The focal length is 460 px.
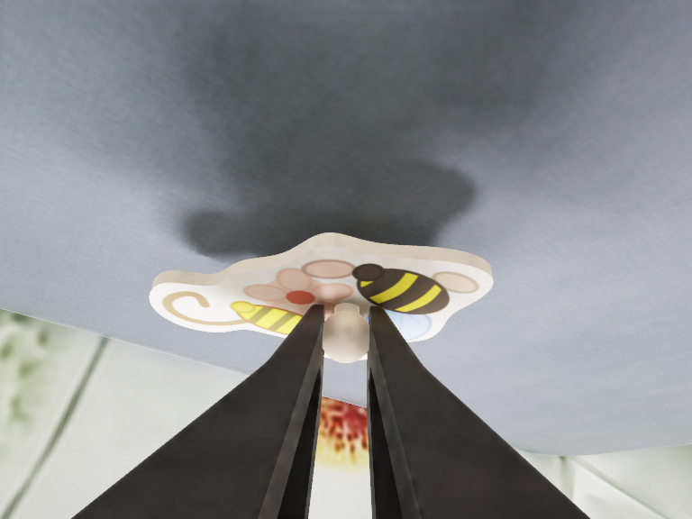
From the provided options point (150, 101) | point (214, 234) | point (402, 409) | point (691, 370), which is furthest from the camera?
point (691, 370)

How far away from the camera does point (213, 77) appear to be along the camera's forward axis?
0.285 ft

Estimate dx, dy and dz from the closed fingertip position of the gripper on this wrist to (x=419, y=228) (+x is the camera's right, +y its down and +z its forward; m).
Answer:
(0.020, -0.025, 0.007)

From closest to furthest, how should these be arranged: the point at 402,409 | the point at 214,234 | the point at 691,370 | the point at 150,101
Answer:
the point at 402,409, the point at 150,101, the point at 214,234, the point at 691,370

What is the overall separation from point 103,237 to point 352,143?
81mm

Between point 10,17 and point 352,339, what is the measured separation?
0.09 metres

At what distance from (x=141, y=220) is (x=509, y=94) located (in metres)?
0.10

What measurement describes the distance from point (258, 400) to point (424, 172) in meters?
0.06

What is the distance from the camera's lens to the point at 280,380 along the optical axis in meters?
0.07

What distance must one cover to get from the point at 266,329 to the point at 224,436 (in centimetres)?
6.9

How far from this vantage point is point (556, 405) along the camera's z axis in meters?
0.26

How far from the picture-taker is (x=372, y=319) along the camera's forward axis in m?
0.10

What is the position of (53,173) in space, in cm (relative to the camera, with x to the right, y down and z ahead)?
(-7.0, -2.1, 11.0)

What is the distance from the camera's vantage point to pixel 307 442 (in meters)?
0.10

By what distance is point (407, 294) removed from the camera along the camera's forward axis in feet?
0.35

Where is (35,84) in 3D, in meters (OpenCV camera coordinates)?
(-0.060, -0.034, 0.089)

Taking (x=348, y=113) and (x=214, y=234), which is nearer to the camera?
(x=348, y=113)

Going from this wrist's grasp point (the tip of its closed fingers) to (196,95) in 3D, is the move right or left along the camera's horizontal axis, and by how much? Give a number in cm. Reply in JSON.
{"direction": "left", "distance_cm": 2.9}

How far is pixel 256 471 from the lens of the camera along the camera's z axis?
0.174 ft

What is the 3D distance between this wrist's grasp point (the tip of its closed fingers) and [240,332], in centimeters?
8.3

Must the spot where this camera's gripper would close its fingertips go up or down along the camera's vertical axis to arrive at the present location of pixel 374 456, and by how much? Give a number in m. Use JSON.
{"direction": "down", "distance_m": 0.025}

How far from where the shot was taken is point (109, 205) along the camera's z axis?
12.0 centimetres

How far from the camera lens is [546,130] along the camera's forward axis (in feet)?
0.31

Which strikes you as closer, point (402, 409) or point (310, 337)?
point (402, 409)

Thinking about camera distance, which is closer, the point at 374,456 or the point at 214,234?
the point at 374,456

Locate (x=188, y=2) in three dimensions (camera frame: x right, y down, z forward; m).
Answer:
(-0.026, -0.042, 0.075)
